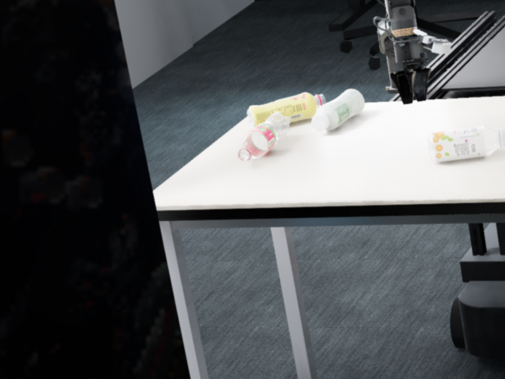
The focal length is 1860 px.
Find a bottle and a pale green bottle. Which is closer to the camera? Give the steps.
Bottle: at (485, 139), depth ≈ 403.1 cm
Pale green bottle: at (346, 103), depth ≈ 445.5 cm
Depths: 403.1 < 445.5
Closer to the camera: bottle
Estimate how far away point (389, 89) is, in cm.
458.3
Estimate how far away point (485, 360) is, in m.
4.861
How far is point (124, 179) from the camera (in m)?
3.932
